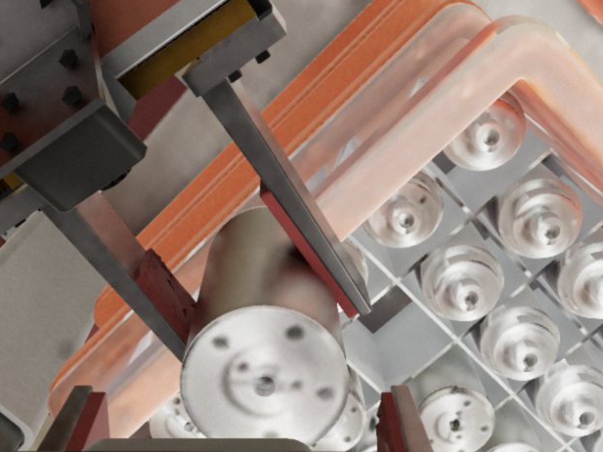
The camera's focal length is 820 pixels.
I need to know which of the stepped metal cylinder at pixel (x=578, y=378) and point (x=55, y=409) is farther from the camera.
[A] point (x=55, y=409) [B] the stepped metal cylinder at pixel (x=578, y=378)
[A] point (x=55, y=409)
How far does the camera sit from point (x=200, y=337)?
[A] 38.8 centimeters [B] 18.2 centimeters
[B] 18.2 centimeters
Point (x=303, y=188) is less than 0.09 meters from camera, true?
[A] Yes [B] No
[B] No
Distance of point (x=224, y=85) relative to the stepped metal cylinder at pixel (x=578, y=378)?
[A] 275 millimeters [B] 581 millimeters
[A] 275 millimeters
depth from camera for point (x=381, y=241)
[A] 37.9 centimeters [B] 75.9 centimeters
[A] 37.9 centimeters
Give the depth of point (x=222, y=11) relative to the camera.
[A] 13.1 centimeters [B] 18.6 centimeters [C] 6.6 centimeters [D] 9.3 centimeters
[B] 18.6 centimeters
